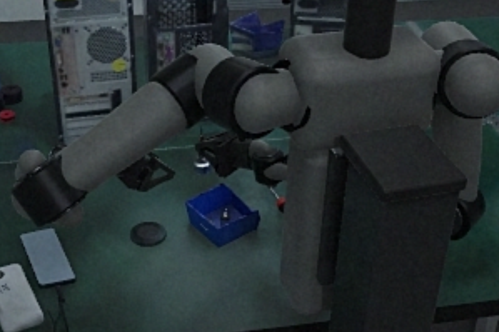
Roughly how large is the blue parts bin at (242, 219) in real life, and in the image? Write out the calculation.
True size: about 11.5 cm
Edge pixels: (195, 228), (245, 203)
Apparent size = sqrt((245 - 195)^2 + (228 - 203)^2) = 56 px
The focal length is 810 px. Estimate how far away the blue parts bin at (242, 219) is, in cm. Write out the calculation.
Depth = focal length * true size / apparent size = 810 * 11.5 / 56 = 166.3 cm
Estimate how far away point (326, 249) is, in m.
1.099
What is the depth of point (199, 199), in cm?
161.0
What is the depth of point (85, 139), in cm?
104.5
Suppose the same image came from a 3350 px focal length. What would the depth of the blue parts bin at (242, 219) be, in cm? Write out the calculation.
Depth = focal length * true size / apparent size = 3350 * 11.5 / 56 = 687.9 cm
